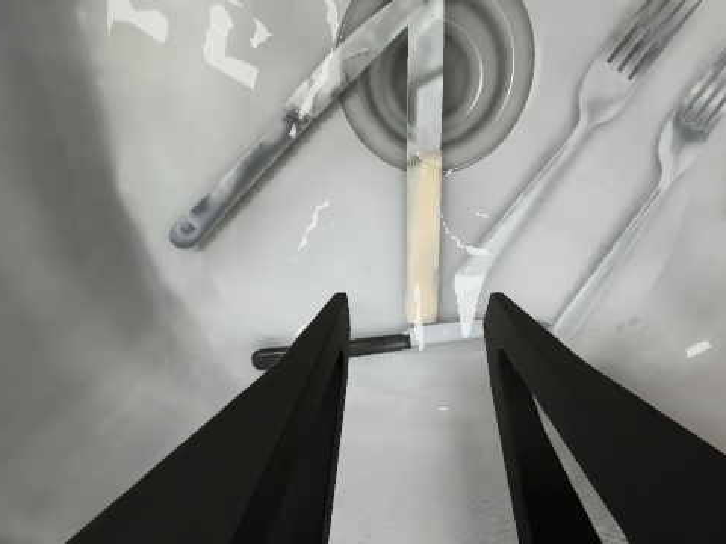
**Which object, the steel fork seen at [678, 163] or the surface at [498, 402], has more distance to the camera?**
The steel fork seen at [678, 163].

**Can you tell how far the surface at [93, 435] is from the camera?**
17.7 cm.

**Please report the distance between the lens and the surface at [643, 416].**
4.3 cm.

